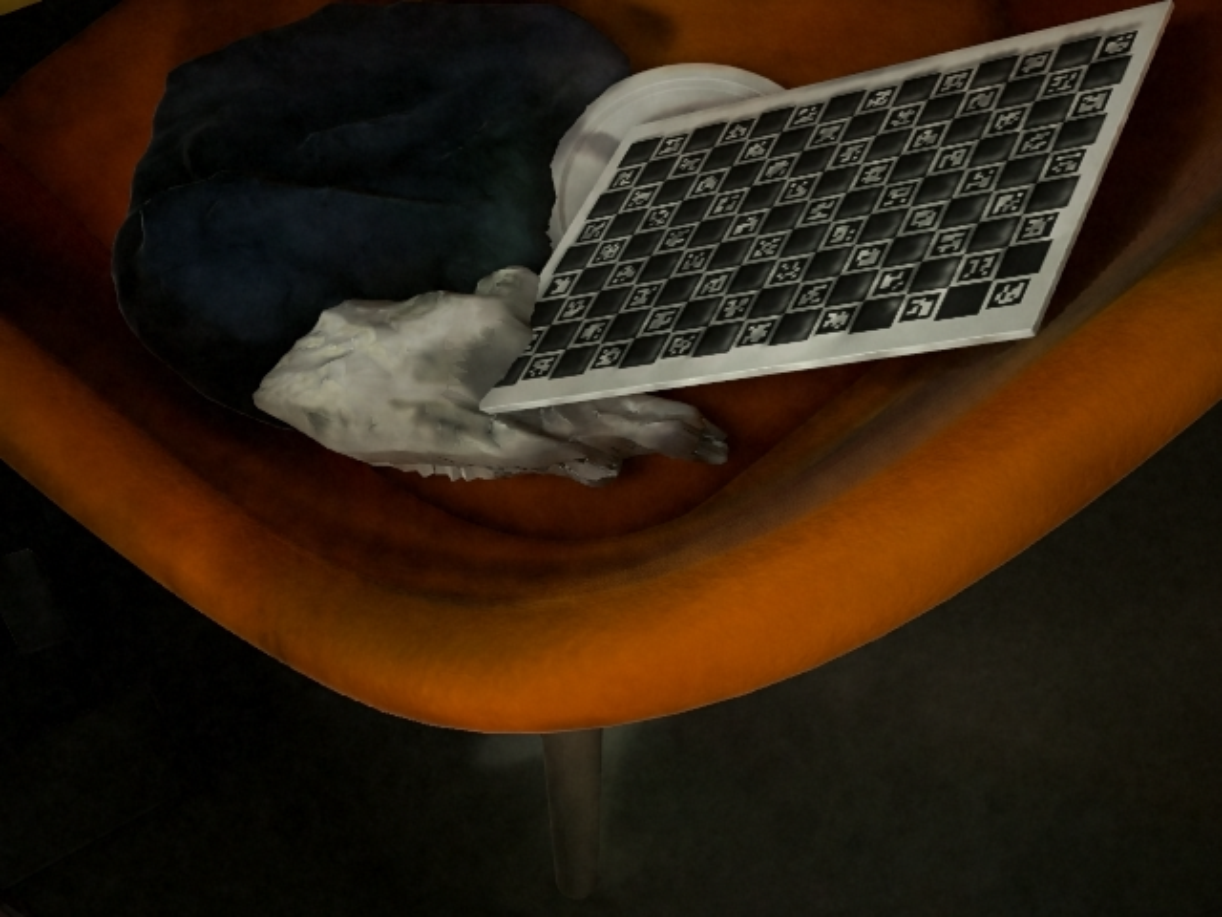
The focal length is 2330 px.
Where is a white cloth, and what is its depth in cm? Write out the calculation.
Location: (375, 379)
Opposite edges: (488, 479), (496, 271)
Span in the image = sqrt((496 - 488)**2 + (479 - 271)**2) = 208 px
Real span ~ 9.8 cm
Distance from the camera = focal length * real span / span in the image = 2330 * 9.8 / 208 = 109.8 cm
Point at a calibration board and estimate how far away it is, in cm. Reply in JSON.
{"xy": [699, 247], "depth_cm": 106.1}
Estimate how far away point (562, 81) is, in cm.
117.2
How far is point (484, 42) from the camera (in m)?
1.17
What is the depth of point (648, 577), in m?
0.81
